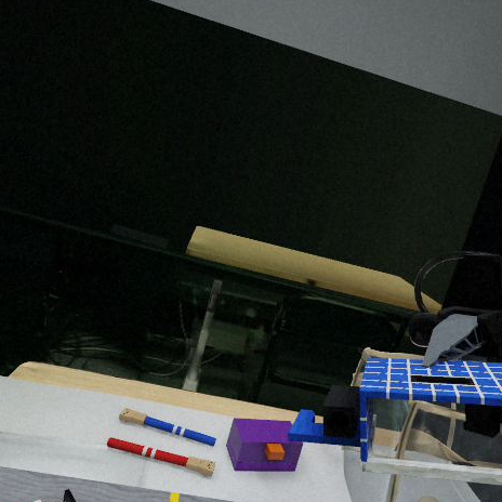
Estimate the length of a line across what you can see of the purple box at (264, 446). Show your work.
Actual span ≈ 7.3 cm
Opposite edges: (264, 420), (264, 471)
Apparent span = 471 - 420 = 51 px
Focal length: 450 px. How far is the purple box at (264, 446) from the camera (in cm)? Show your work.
Depth = focal length × actual span / apparent span = 450 × 7.3 / 51 = 64.4 cm
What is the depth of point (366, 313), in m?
1.653
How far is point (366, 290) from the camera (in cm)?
176.6
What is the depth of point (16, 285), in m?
1.511
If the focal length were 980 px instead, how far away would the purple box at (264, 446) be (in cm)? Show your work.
Depth = focal length × actual span / apparent span = 980 × 7.3 / 51 = 140.3 cm
